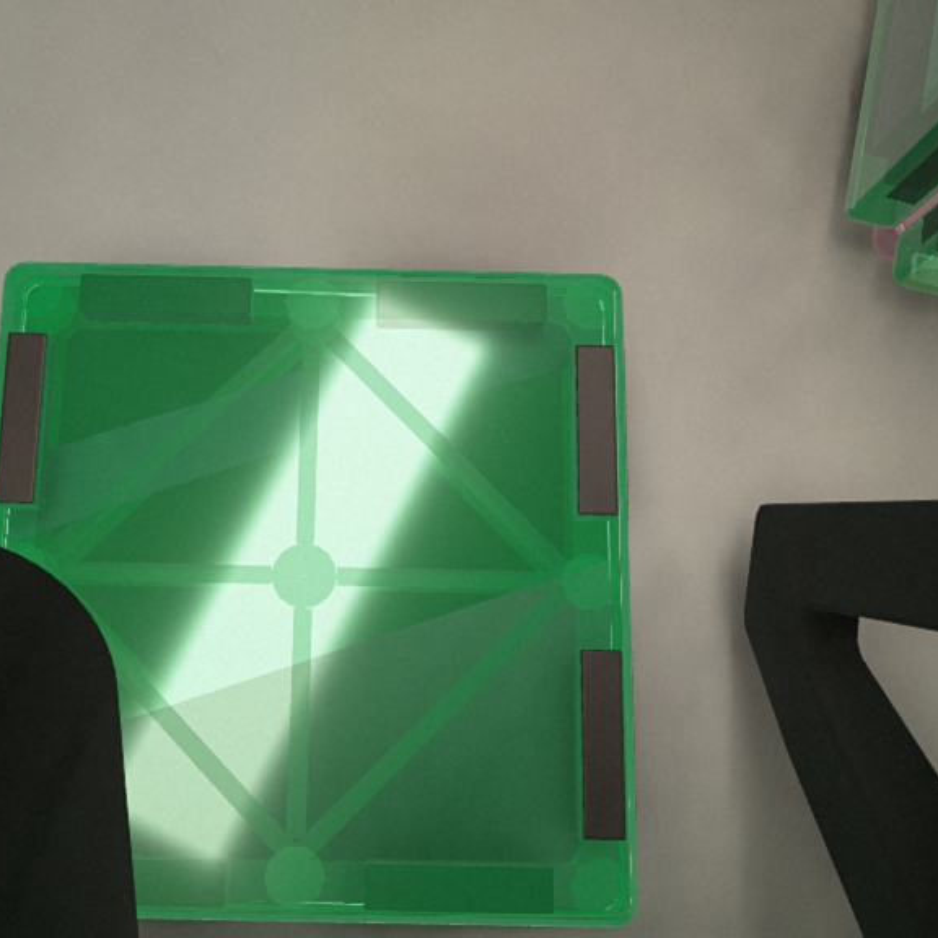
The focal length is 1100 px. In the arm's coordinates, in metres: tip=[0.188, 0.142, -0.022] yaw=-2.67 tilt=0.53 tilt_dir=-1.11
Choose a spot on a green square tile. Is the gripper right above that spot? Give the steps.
Green square tile: pixel (272, 534)
Spot straight below the gripper: (297, 567)
Gap right in the picture ≈ -0.003 m
Gap up in the picture ≈ 0.004 m
Picture right, in the arm's axes = (cos(yaw), sin(yaw)) = (cos(-2.67), sin(-2.67)) = (-0.891, -0.454)
Picture up, in the arm's axes = (-sin(yaw), cos(yaw)) = (0.454, -0.891)
Move = gap right × picture right + gap up × picture up = -0.003 × (-0.891, -0.454) + 0.004 × (0.454, -0.891) = (0.004, -0.002) m
Target = tip + move = (0.188, 0.142) + (0.004, -0.002) = (0.192, 0.140) m
Length of the move = √(0.004² + (-0.002)²) = 0.004 m
Lined up (within 0.02 m)? 0.004 < 0.02, so yes
